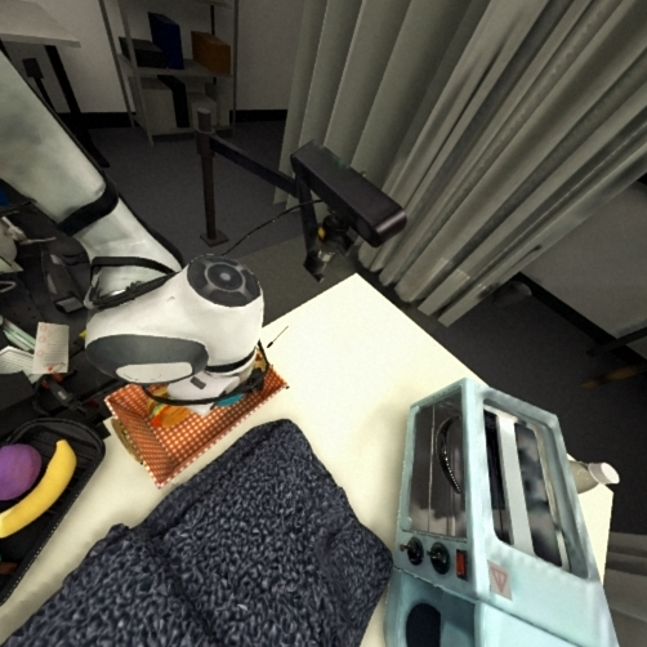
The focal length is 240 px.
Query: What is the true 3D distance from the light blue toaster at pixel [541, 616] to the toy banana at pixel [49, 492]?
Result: 26.9 inches
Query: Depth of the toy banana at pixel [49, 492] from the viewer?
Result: 11.1 inches
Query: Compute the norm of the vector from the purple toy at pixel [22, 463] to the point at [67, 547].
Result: 5.8 inches
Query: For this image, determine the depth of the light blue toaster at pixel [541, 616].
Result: 11.4 inches
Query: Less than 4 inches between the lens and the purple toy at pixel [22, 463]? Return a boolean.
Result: false
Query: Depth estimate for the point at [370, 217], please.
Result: 10.4 inches
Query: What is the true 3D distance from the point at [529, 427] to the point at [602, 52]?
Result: 63.7 inches
